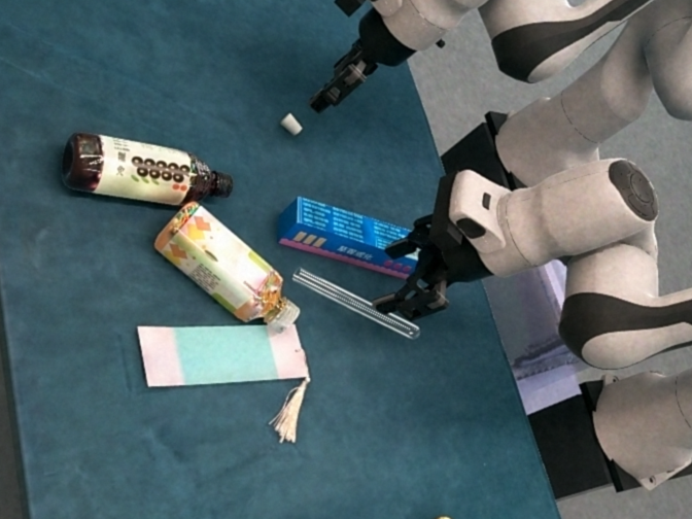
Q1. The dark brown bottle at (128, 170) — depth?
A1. 0.933 m

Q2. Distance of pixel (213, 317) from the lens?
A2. 0.982 m

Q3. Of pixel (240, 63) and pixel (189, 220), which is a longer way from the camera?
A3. pixel (240, 63)

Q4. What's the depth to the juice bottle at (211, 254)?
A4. 0.950 m

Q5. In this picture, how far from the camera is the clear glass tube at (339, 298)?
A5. 1.082 m

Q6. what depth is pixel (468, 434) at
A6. 1.128 m

